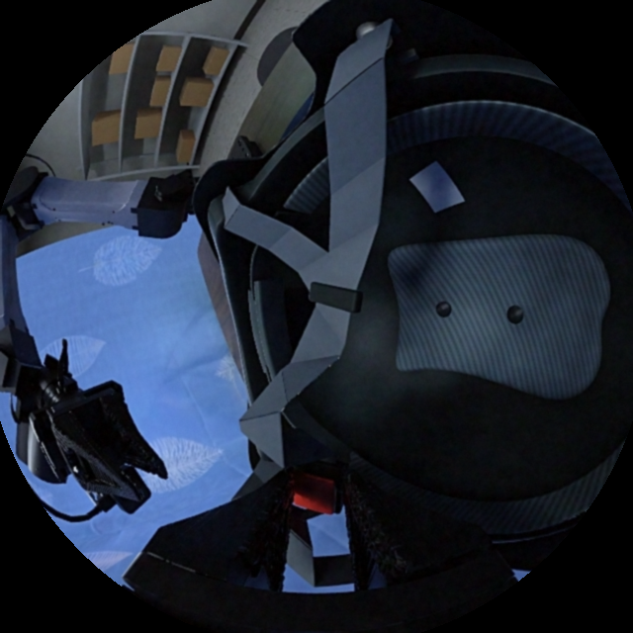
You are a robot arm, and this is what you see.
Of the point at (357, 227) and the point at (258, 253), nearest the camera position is the point at (357, 227).
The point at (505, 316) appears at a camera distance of 103 millimetres.
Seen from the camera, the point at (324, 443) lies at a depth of 126 millimetres.
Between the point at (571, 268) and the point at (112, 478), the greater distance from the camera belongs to the point at (112, 478).
